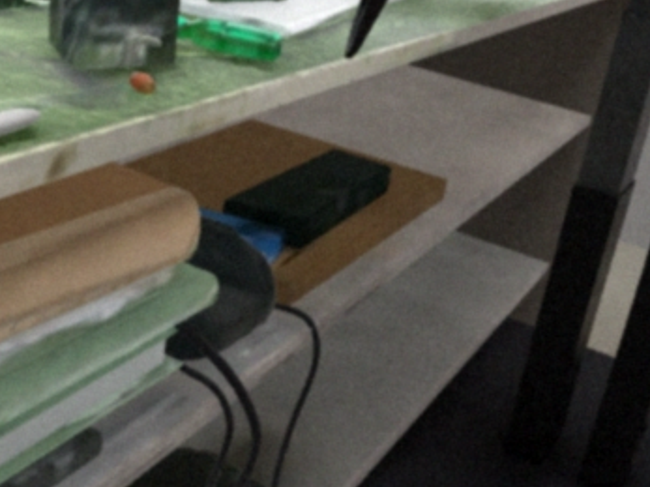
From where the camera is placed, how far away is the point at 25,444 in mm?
560

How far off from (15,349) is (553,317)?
72.0cm

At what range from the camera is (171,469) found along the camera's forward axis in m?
0.949

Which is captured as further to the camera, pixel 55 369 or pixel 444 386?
pixel 444 386

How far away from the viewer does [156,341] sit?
64.4cm

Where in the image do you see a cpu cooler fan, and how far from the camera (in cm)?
(128,19), 55.4 cm

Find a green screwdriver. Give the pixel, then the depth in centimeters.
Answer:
[205,29], 61.5 centimeters

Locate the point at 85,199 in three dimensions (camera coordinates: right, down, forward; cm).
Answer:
(-13.9, -2.6, 56.8)

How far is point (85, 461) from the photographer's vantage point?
0.589 m

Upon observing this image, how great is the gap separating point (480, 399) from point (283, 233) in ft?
1.789

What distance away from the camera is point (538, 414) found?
1139 millimetres

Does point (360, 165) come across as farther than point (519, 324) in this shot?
No

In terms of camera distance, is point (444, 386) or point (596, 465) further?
point (444, 386)

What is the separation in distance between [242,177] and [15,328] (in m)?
0.515

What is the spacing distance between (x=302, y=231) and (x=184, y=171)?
0.196 m

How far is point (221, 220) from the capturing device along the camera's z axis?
840 mm

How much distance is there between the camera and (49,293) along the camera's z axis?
50.9 cm

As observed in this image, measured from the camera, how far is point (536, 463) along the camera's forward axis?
3.805ft

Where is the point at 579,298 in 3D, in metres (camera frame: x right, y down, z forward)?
(0.282, 0.061, 1.070)

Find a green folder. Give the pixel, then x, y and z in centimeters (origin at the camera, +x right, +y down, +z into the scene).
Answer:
[126,328], at (-11.3, 4.9, 55.8)
